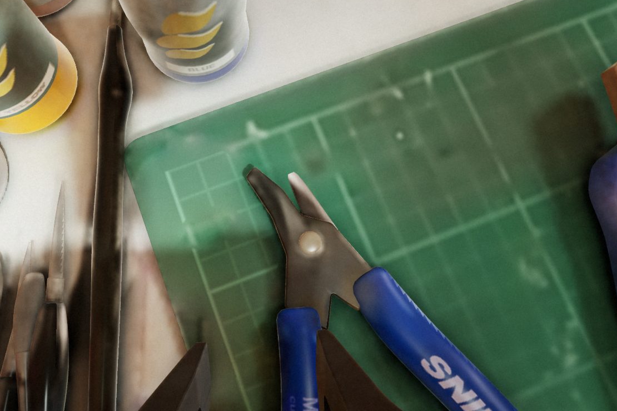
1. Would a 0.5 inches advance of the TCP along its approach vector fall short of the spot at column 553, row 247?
Yes
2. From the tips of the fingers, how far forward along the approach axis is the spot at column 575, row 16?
2.9 inches
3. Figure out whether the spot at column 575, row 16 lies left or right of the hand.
Right
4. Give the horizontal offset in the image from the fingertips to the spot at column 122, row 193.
1.7 inches to the left
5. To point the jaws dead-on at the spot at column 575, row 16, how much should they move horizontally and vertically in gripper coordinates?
4.2 inches to the right, then 3.1 inches up
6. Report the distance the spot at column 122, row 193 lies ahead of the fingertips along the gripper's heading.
1.5 inches
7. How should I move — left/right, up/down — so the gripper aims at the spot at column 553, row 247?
3.5 inches to the right, then 0.5 inches up
